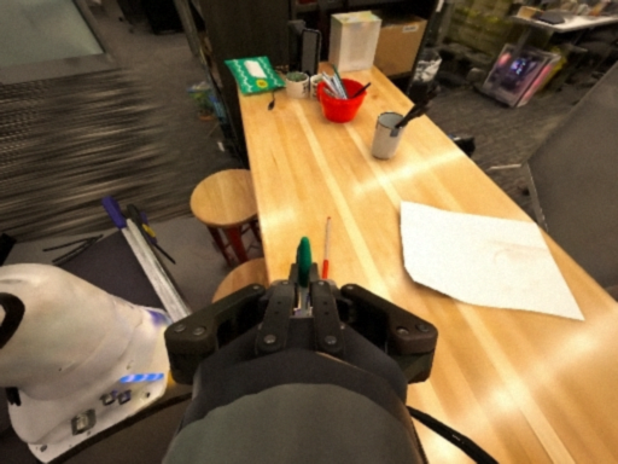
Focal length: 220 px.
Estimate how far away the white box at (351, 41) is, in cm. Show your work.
Real span ~ 18.4 cm
Edge pixels: (329, 40), (376, 43)
Apparent span = sqrt((376 - 329)**2 + (43 - 40)**2) = 47 px
Depth = focal length * real span / apparent span = 220 * 18.4 / 47 = 86.1 cm
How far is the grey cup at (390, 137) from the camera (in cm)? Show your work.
Real span ~ 6.9 cm
Edge pixels: (374, 130), (400, 141)
Apparent span = sqrt((400 - 374)**2 + (141 - 130)**2) = 28 px
Depth = focal length * real span / apparent span = 220 * 6.9 / 28 = 54.2 cm
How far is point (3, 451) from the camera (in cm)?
31.4
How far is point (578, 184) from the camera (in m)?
1.240
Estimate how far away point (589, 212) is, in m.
1.138
